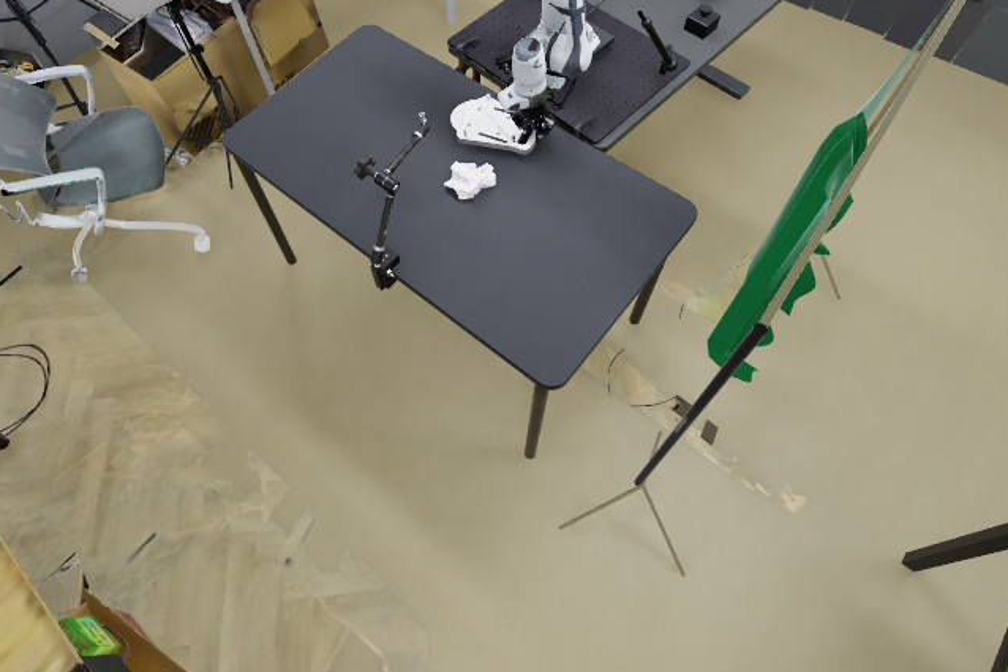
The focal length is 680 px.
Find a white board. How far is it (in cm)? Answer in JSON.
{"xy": [495, 130], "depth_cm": 203.1}
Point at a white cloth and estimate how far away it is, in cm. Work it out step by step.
Location: (479, 179)
Opposite edges: (450, 179), (495, 182)
Apparent size = sqrt((495 - 450)^2 + (182 - 179)^2) = 45 px
Physical size ≈ 13.1 cm
Depth = focal length * physical size / apparent size = 680 * 13.1 / 45 = 198.0 cm
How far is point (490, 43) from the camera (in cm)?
227.0
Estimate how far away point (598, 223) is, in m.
1.86
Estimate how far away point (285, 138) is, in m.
2.11
